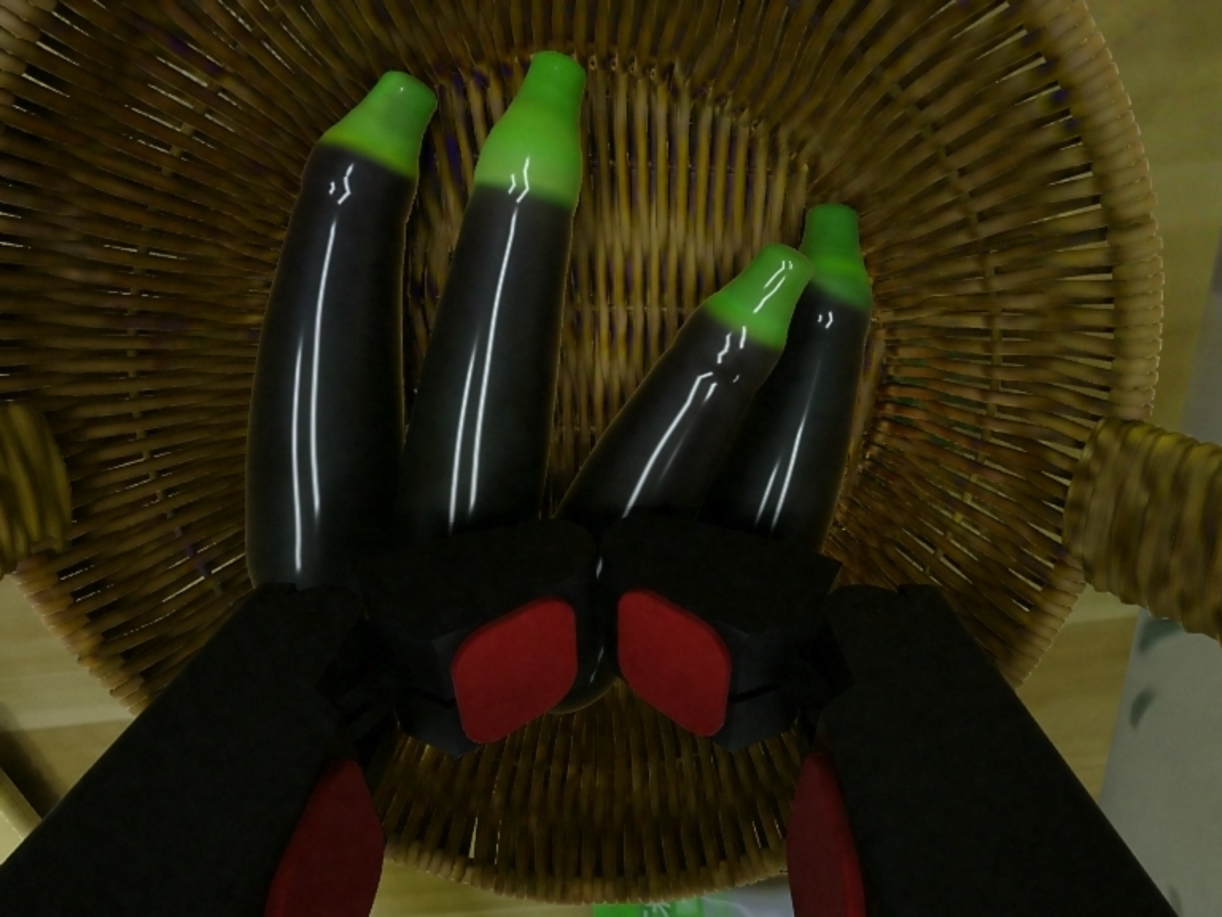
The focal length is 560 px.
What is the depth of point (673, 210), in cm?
17.3
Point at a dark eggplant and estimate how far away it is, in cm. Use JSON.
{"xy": [478, 336], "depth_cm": 14.5}
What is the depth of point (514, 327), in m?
0.15
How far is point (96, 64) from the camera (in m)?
0.11
